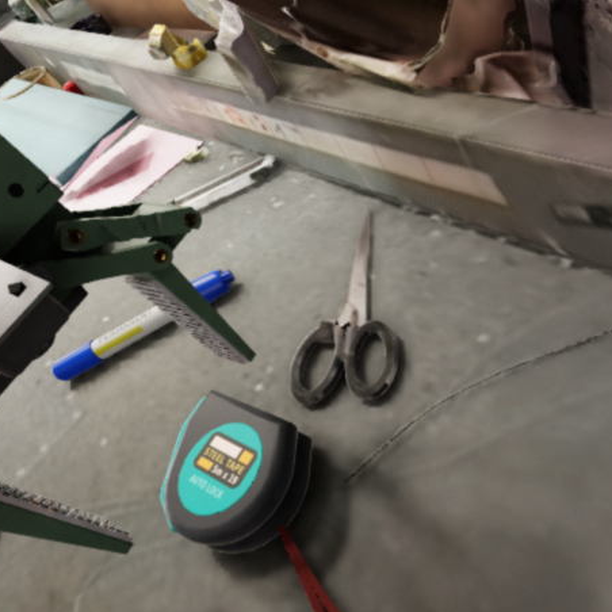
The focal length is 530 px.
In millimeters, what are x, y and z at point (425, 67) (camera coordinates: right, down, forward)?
(81, -147, 320)

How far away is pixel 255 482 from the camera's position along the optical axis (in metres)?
0.28

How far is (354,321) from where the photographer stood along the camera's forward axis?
0.35 meters

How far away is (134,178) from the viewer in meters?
0.63

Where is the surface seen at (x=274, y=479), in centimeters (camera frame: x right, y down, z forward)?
(-0.8, 8.8, 27.6)

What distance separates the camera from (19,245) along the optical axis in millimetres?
206

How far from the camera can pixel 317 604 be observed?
25.6 cm

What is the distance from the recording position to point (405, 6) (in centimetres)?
34.8

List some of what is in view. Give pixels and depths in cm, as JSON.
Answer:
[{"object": "tape measure", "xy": [221, 448], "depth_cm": 30.3}, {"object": "scissors", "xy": [345, 314], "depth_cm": 36.0}]

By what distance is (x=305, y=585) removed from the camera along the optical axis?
26.3 cm

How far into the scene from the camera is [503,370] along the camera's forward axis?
0.909 ft
